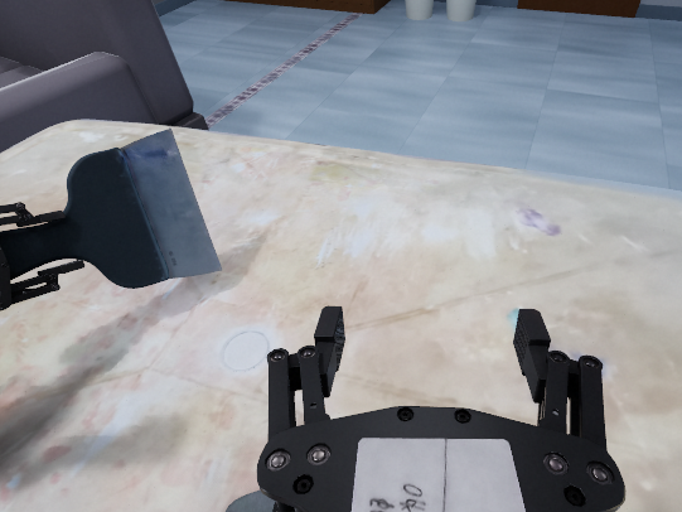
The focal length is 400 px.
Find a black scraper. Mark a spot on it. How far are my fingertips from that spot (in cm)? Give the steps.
Where the fingertips would meet: at (429, 328), depth: about 16.4 cm
Black scraper: at (109, 194), depth: about 41.4 cm
Ahead = object depth - fingertip depth = 41.4 - 16.4 = 25.0 cm
Right of the fingertips: about -30.6 cm
Down from the fingertips: about -9.3 cm
Straight-line distance = sqrt(ahead^2 + right^2 + down^2) = sqrt(25.0^2 + (-30.6)^2 + (-9.3)^2) = 40.6 cm
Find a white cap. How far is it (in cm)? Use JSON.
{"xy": [246, 352], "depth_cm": 43.8}
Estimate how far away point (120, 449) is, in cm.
37.4
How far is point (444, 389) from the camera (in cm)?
40.4
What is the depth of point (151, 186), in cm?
43.7
